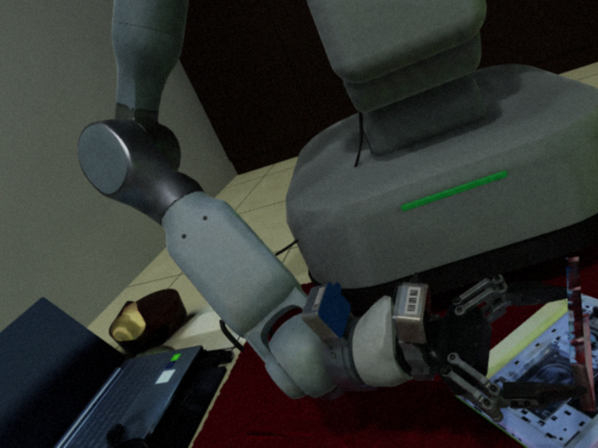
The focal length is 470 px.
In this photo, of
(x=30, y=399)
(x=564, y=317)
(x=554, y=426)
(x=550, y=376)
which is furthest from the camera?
(x=30, y=399)

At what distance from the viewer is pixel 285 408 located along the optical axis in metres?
0.765

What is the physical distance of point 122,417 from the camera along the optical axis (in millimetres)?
867

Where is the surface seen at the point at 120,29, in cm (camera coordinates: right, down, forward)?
(-21.8, -23.9, 59.4)

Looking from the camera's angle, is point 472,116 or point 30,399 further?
point 30,399

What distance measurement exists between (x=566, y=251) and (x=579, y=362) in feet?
1.443

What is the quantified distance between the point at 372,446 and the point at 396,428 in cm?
4.0

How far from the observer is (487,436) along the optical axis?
0.572 m

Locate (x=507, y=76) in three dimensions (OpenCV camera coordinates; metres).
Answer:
(0.416, -0.294, 0.920)

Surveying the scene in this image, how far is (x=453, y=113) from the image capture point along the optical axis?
751 millimetres

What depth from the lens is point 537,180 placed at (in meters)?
0.669

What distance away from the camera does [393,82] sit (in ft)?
2.177

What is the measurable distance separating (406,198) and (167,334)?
70.4 cm

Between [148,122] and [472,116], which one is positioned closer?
[148,122]

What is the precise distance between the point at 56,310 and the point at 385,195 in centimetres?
74.4

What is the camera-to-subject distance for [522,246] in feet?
2.333

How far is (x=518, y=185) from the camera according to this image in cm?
67.5
